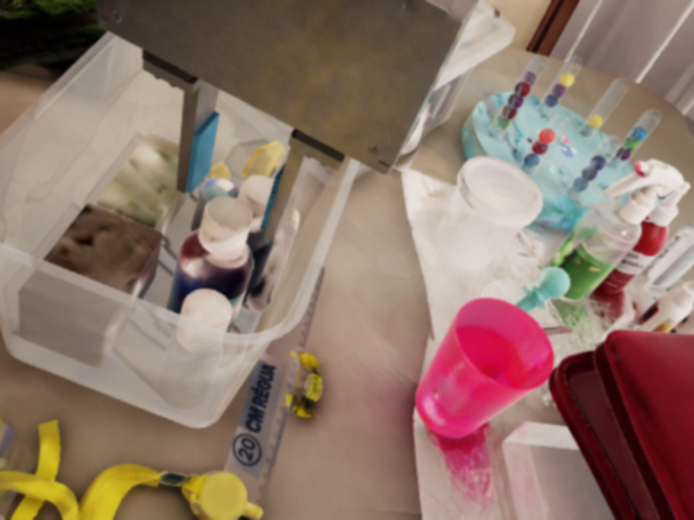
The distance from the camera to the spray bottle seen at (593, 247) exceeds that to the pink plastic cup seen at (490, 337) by 97 mm.
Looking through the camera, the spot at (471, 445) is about 474 mm away.
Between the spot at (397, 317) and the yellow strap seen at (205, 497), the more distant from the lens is the spot at (397, 317).
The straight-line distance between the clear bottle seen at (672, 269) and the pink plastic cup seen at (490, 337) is 259 mm.
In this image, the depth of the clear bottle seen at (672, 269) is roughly 628 mm.
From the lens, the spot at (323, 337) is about 493 mm away.
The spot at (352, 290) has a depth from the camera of 531 mm.
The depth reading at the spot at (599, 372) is 453 mm.
